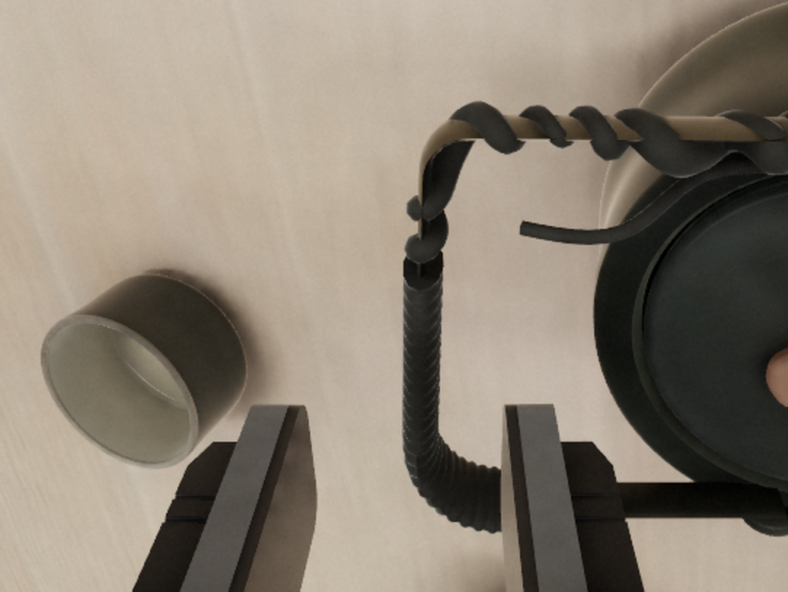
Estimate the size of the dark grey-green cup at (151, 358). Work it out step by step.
Real size ≈ 6.3 cm
Endpoints: (78, 432), (210, 300)
Size in pixels = sqrt((210 - 78)^2 + (432 - 300)^2) = 187 px
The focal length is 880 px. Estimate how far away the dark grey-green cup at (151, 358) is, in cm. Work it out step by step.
Depth = focal length * real size / size in pixels = 880 * 6.3 / 187 = 29.6 cm
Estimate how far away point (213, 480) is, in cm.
11.1
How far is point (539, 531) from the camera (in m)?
0.098
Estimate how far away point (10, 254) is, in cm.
30.7
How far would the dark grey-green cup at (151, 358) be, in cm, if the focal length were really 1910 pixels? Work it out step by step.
Depth = focal length * real size / size in pixels = 1910 * 6.3 / 187 = 64.3 cm
